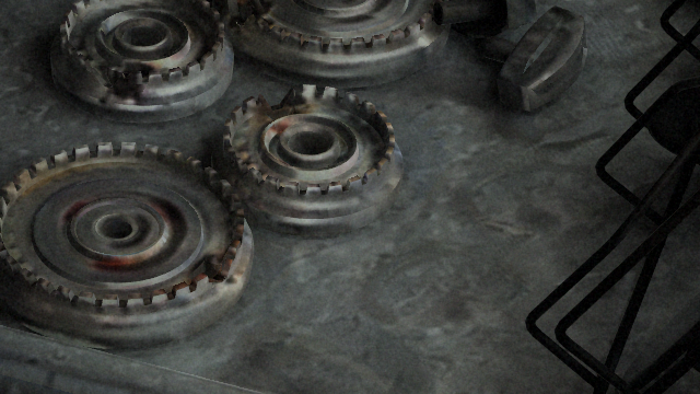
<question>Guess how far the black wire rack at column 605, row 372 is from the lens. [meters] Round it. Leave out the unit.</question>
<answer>0.86</answer>
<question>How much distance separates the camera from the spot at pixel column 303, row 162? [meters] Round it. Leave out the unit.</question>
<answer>0.98</answer>
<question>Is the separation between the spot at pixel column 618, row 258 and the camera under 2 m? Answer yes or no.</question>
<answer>Yes</answer>
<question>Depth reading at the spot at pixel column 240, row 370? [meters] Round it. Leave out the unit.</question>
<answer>0.91</answer>
